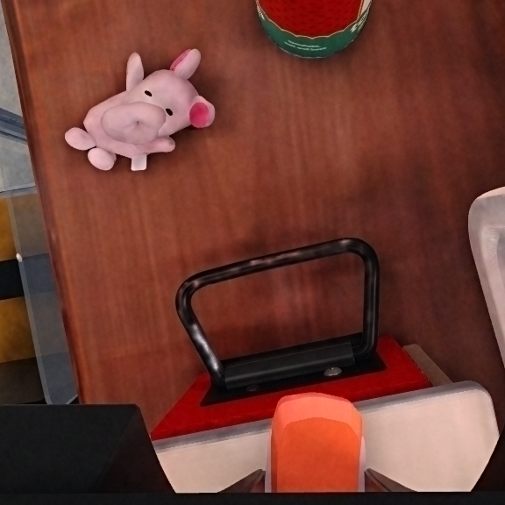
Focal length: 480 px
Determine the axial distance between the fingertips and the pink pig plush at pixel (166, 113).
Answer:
0.152 m.
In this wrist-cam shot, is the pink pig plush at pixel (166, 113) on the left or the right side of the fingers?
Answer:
Left.
